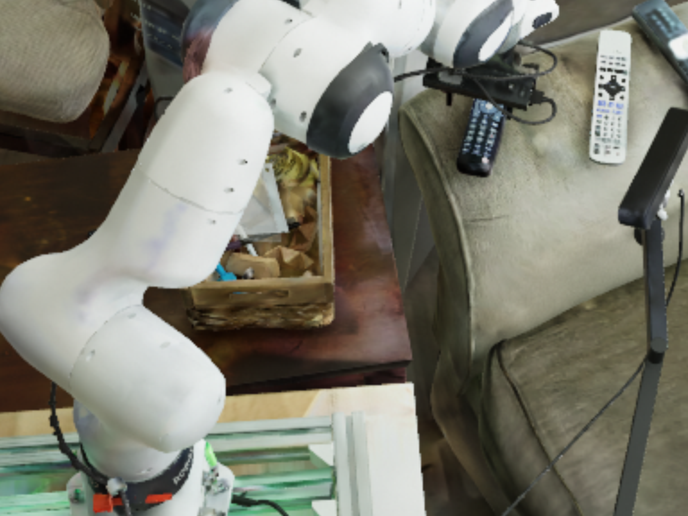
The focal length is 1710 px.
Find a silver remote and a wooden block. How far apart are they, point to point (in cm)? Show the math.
Silver remote: pixel (606, 74), depth ≈ 235.6 cm
Wooden block: pixel (237, 260), depth ≈ 230.2 cm
Difference in the image plane ≈ 56.2 cm
Depth difference = 235.6 − 230.2 = 5.4 cm
Total distance = √(difference in the image plane² + depth difference²) = √(56.2² + 5.4²) = 56.5 cm
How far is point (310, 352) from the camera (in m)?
2.289
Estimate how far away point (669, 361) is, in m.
2.466
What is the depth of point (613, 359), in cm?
246.3
